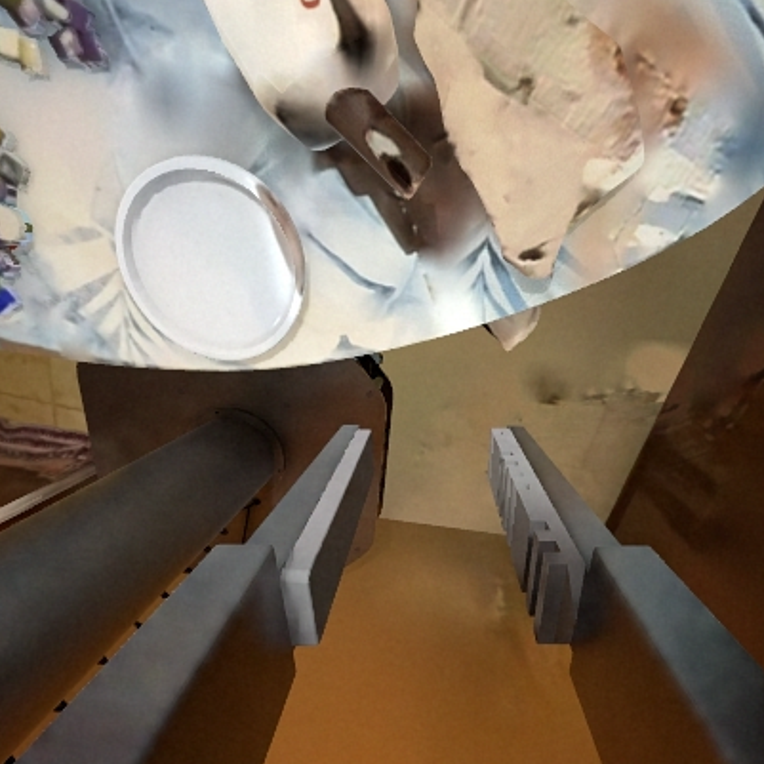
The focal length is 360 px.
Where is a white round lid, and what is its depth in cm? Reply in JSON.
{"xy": [250, 265], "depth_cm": 23.7}
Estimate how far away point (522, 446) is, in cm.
7.0
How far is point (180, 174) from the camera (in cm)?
22.0
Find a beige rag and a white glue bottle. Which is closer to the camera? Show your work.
Beige rag: at (494, 52), depth ~ 19.7 cm
White glue bottle: at (307, 75), depth ~ 15.9 cm
Compare the depths: 15.9 < 19.7
Answer: white glue bottle
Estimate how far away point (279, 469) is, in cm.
72.3
